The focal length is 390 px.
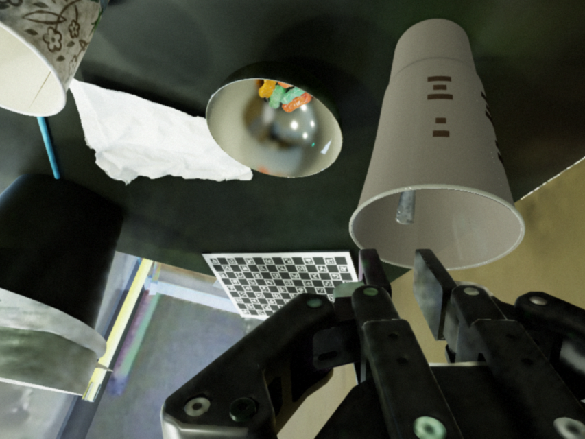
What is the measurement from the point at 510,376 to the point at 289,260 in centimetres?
61.9

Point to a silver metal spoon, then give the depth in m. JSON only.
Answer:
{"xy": [409, 203], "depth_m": 0.278}

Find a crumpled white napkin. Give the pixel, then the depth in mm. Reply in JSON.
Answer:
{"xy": [165, 149], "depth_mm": 480}

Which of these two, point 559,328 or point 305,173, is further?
point 305,173

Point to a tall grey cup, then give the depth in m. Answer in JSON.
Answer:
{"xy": [436, 134], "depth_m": 0.209}

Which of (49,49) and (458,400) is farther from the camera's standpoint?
(49,49)

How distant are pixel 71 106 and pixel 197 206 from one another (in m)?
0.213

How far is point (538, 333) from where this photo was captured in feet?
0.362

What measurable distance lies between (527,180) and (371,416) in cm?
42.6

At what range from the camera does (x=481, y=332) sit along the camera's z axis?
95 millimetres

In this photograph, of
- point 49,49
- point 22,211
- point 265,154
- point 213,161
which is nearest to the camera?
point 49,49

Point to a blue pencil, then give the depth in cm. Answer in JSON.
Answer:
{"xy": [40, 119], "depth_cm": 48.5}

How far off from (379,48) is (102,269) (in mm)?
526

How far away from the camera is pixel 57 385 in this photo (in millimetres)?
506

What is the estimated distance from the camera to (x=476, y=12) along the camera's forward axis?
0.908 ft

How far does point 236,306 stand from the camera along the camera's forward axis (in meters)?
0.855

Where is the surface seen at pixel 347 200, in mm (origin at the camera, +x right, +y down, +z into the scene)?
(75, -26, 519)

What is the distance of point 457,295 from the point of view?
4.68 inches

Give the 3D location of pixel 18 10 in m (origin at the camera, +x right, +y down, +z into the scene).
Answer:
(-0.164, -0.126, 0.243)

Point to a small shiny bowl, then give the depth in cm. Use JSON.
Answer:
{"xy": [249, 122], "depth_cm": 39.4}

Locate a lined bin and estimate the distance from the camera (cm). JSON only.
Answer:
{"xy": [50, 344], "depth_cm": 50.2}

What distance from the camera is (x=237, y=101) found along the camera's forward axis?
1.229 feet

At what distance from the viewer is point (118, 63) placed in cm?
39.2
